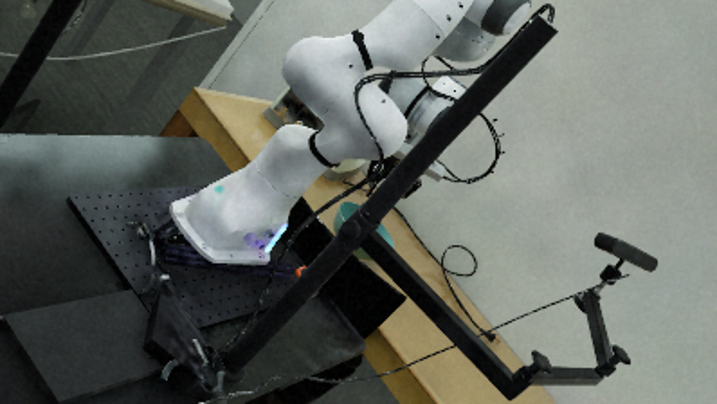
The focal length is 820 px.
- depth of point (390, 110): 139 centimetres.
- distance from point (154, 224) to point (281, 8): 141 centimetres.
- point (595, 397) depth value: 217 centimetres.
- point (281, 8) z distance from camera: 268 centimetres.
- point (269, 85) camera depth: 271 centimetres.
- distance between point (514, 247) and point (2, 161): 141 centimetres.
